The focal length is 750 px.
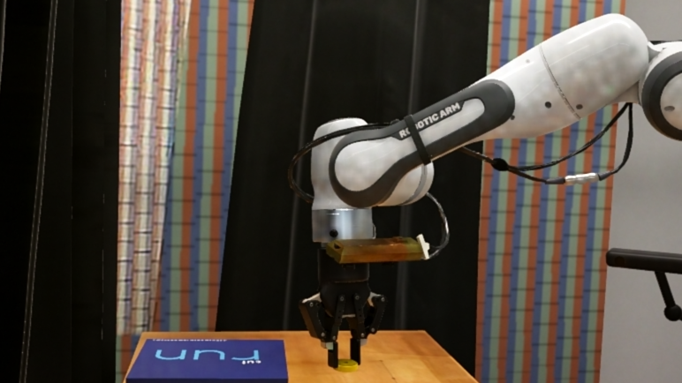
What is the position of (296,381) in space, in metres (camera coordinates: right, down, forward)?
(-0.075, 0.320, 1.266)

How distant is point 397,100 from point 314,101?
0.616ft

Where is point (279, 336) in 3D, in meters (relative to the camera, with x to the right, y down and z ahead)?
(-0.125, 0.297, 1.544)

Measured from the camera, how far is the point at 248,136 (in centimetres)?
160.9

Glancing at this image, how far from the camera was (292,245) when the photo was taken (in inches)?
67.31

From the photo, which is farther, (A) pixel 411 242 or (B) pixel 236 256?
(B) pixel 236 256

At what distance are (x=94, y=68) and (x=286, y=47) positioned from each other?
1.381ft

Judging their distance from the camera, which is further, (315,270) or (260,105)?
(315,270)

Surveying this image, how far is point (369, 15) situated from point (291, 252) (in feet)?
1.83

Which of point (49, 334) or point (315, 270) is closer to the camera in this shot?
point (49, 334)

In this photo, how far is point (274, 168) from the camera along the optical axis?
64.58 inches

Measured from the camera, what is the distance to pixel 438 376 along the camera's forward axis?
1.32m

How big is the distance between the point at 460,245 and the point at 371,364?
49.2 cm

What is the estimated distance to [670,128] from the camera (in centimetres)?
84.1

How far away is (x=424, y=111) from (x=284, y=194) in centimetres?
76.0

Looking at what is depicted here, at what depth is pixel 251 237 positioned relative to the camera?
163.4 cm

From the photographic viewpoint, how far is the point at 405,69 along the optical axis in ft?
5.52

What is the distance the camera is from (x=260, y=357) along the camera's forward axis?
0.98m

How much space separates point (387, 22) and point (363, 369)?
765 mm

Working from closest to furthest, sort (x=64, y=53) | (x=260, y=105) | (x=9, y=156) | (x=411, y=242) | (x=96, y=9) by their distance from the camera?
(x=9, y=156) → (x=411, y=242) → (x=64, y=53) → (x=96, y=9) → (x=260, y=105)

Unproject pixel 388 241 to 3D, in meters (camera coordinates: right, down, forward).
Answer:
(0.066, 0.070, 1.051)

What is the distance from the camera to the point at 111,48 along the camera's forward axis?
58.35 inches

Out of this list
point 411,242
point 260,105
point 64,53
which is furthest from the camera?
point 260,105
